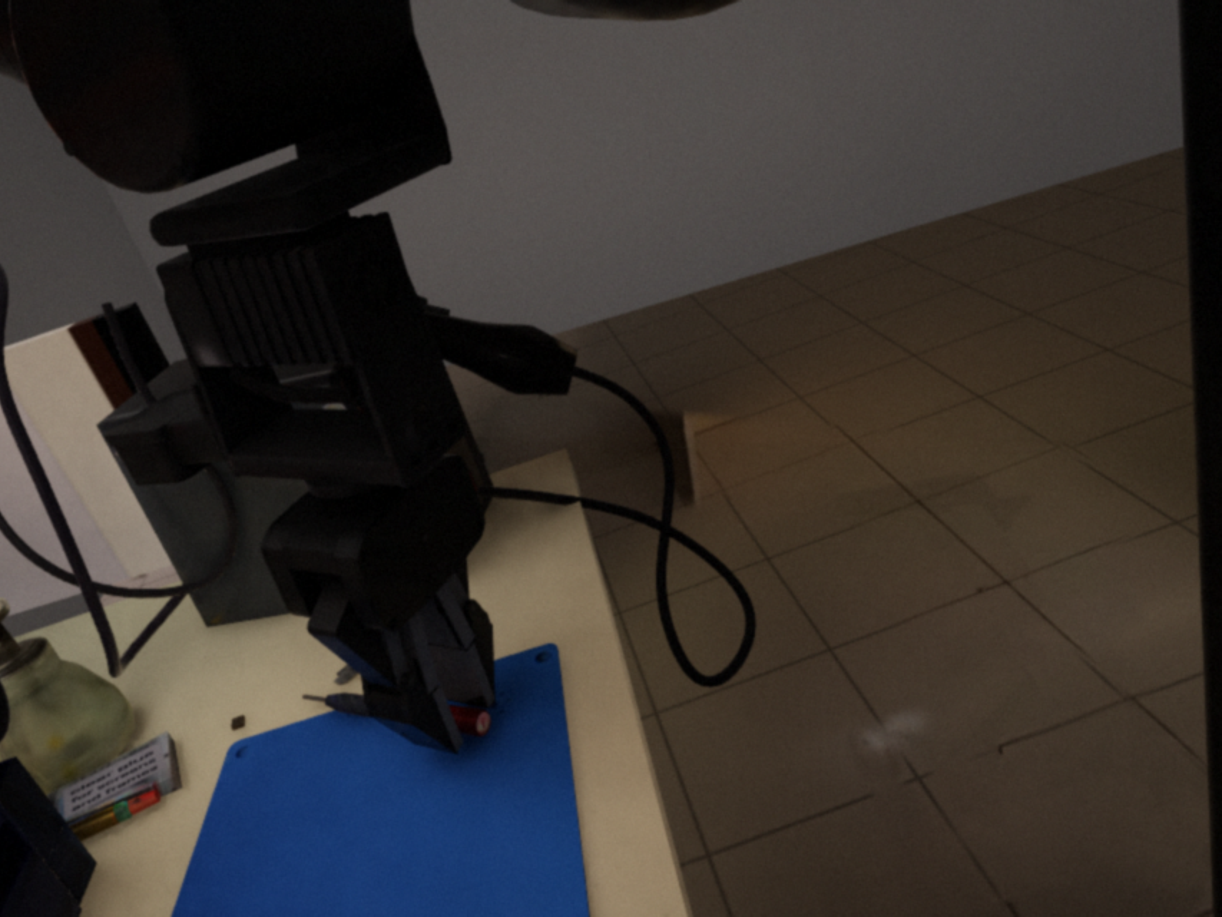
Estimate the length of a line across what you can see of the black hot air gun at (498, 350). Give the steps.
Physical size ≈ 4.1 cm
Endpoints: (494, 383), (502, 324)
Size in pixels = √((502 - 494)² + (383 - 324)²) = 60 px
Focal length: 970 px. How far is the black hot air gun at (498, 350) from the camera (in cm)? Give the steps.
Distance = focal length × physical size / size in pixels = 970 × 4.1 / 60 = 66.3 cm
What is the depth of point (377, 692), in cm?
43.4
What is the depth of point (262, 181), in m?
0.37
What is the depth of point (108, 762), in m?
0.54
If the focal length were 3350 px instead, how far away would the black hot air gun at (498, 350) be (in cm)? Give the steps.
Distance = focal length × physical size / size in pixels = 3350 × 4.1 / 60 = 228.9 cm
